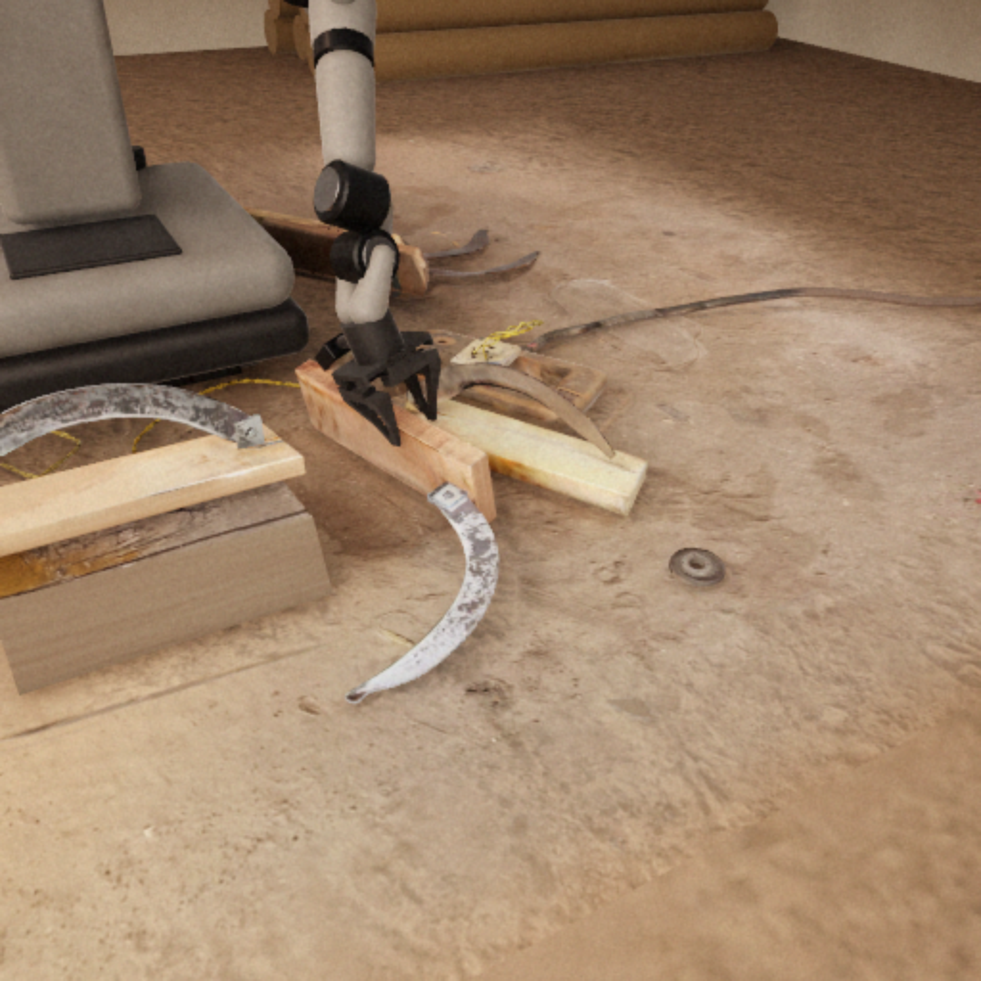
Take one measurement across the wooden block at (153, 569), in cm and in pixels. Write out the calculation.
Actual span ~ 12.3 cm
Edge pixels: (137, 519), (177, 643)
Span in pixels = sqrt((177 - 137)**2 + (643 - 519)**2) = 130 px
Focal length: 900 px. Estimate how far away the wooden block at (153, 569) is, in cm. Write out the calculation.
Distance = focal length * actual span / span in pixels = 900 * 12.3 / 130 = 85.2 cm
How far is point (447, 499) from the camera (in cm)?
98.1
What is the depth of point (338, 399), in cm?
108.2
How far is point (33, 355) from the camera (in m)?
1.091
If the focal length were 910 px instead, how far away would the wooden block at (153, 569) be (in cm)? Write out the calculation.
Distance = focal length * actual span / span in pixels = 910 * 12.3 / 130 = 86.1 cm
